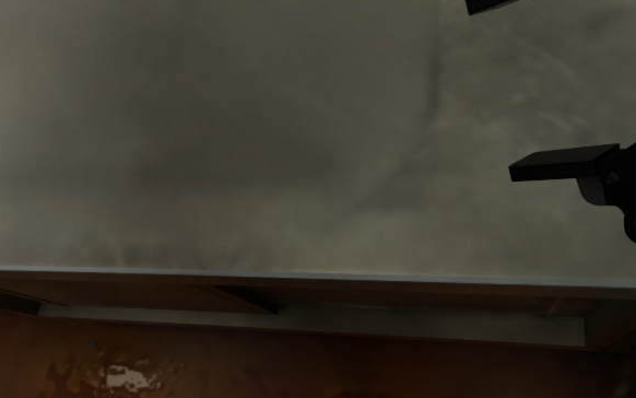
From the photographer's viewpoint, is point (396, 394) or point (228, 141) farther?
point (396, 394)

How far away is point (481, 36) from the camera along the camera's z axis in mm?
541

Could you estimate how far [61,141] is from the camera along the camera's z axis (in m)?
0.655

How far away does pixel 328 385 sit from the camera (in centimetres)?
126.9

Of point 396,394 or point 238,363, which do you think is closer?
point 396,394

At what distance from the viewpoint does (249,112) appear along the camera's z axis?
59.1cm

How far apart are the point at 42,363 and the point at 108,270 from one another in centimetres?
115.7

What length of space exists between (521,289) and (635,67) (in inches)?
8.64

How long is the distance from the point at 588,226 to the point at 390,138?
0.189m

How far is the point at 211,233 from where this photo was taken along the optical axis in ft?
1.815

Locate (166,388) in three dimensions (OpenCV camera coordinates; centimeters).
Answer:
(-38.0, 47.6, 138.5)

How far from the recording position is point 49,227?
0.615 metres

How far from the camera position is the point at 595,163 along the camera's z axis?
0.674 feet

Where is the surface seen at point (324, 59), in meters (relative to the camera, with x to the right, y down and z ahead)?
(0.006, -0.147, 0.586)

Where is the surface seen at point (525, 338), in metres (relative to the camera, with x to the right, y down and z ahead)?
(0.370, 0.249, 0.990)

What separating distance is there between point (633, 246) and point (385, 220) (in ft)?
0.655

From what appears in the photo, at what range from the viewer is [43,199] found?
0.632 meters

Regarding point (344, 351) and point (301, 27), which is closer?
point (301, 27)

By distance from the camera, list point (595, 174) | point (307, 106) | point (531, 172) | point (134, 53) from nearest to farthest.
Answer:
point (595, 174) < point (531, 172) < point (307, 106) < point (134, 53)

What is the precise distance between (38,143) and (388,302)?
0.629m

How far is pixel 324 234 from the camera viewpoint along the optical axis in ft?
1.697

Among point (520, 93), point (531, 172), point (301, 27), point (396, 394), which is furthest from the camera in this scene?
point (396, 394)

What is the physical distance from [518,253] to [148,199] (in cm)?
37.4
